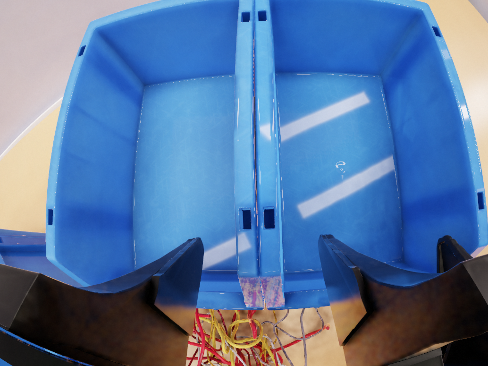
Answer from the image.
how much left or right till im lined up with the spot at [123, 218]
Looks like 13.6 centimeters to the left.
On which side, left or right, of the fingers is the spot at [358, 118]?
That's right.
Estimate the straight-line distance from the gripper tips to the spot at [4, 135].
I'd put it at 43.9 centimeters.
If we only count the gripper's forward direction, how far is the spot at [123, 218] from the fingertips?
I'd say 6.3 centimeters.
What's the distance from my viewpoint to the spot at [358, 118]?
Roughly 25.5 centimeters.
